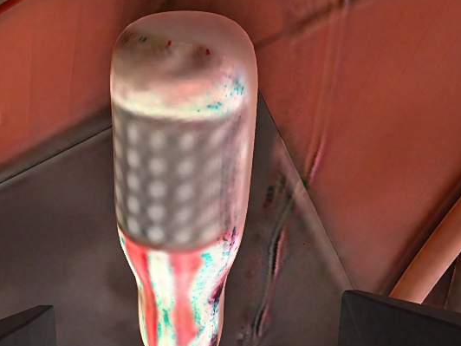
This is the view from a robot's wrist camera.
lateral move to align with the brown curved rod at (x=457, y=225): 8 cm to the right
the brown curved rod at (x=457, y=225) axial distance ahead of gripper: 6 cm
the surface at (x=214, y=209) offset from fingertips: 1 cm to the right, 1 cm up, 3 cm forward
Aim at the striped screwdriver at (x=178, y=218) image vertical direction: up
the surface at (x=174, y=264) offset from the fingertips along pointing direction: 3 cm
